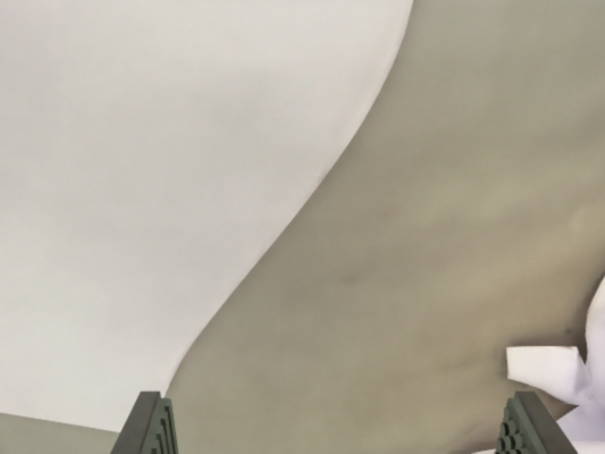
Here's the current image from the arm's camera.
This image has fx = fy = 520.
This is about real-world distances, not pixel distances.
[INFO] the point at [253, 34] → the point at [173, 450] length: 138 mm
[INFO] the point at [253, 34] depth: 186 mm
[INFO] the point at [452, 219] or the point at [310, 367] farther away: the point at [310, 367]
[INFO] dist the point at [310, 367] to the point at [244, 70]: 145 mm
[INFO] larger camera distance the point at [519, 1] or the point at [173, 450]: the point at [519, 1]
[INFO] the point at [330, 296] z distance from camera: 239 mm
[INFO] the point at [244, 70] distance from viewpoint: 192 mm
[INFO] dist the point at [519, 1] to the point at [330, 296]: 140 mm
